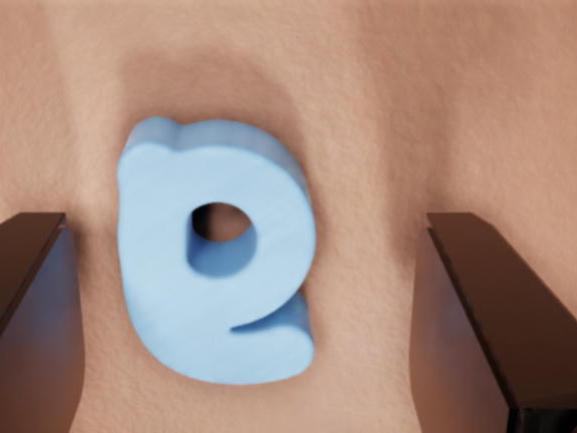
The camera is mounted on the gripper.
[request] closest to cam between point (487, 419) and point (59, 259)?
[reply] point (487, 419)
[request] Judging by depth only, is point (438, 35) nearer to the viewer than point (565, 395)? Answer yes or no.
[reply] no
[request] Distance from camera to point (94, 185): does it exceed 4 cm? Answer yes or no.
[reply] yes
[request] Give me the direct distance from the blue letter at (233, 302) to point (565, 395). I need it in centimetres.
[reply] 4.6
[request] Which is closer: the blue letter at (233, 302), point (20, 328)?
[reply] point (20, 328)
